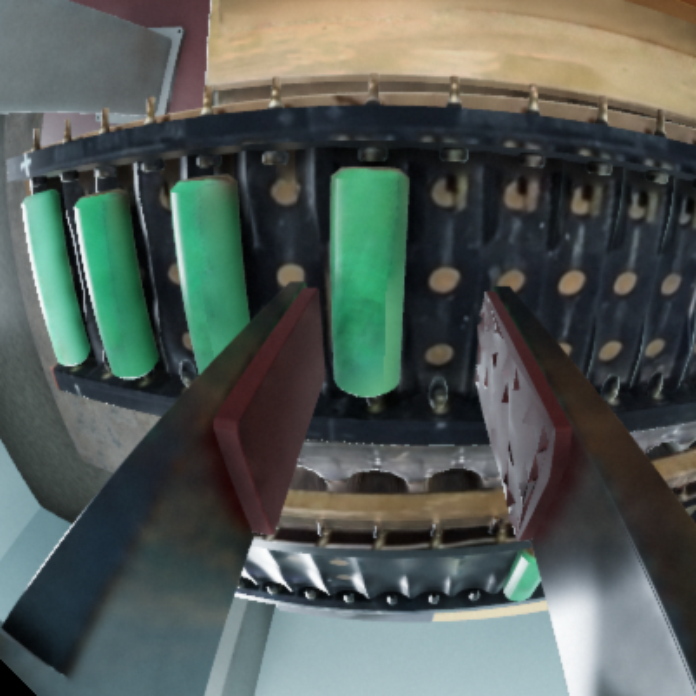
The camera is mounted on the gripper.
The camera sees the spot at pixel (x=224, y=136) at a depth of 8 centimetres.
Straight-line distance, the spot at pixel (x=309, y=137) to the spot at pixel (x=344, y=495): 16 centimetres.
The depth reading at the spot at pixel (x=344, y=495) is 18 centimetres.
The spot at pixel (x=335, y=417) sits 12 centimetres from the camera.
